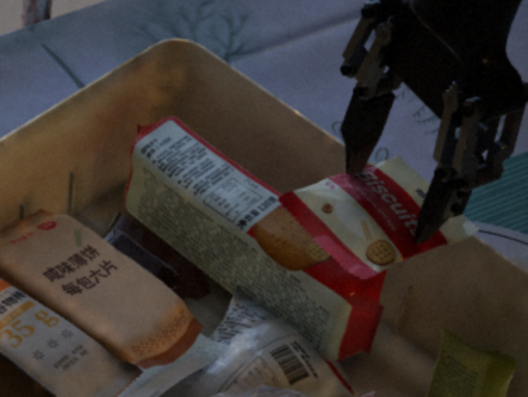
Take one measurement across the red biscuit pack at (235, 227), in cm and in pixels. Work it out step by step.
True size: about 16.8 cm
Endpoints: (130, 151), (376, 331)
Size in pixels = sqrt((376 - 130)^2 + (331 - 151)^2) = 305 px
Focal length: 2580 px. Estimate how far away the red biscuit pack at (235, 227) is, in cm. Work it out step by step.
Depth = focal length * true size / size in pixels = 2580 * 16.8 / 305 = 142.1 cm
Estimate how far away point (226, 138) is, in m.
1.457
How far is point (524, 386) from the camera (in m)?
1.371
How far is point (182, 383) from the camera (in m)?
1.354
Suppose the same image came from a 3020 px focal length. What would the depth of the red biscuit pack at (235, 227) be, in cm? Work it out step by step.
Depth = focal length * true size / size in pixels = 3020 * 16.8 / 305 = 166.3 cm
